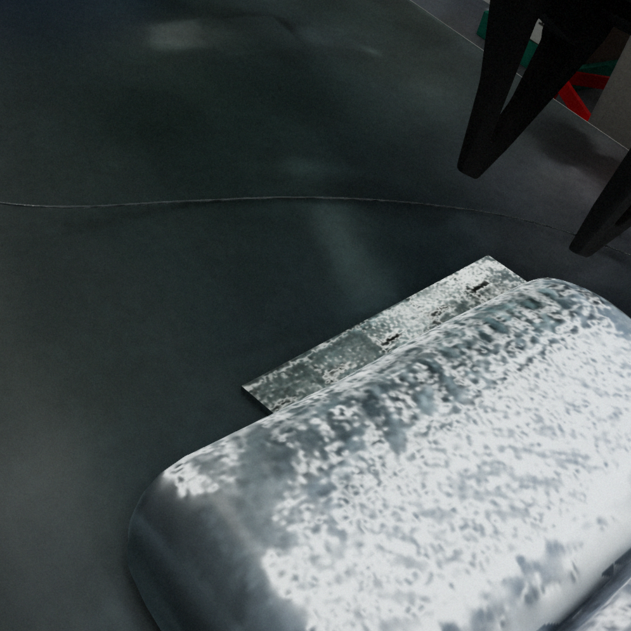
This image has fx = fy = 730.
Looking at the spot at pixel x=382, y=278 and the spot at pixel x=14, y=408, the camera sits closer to the spot at pixel x=14, y=408.
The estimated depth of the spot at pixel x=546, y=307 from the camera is 226 mm.
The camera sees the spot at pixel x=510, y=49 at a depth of 244 mm.
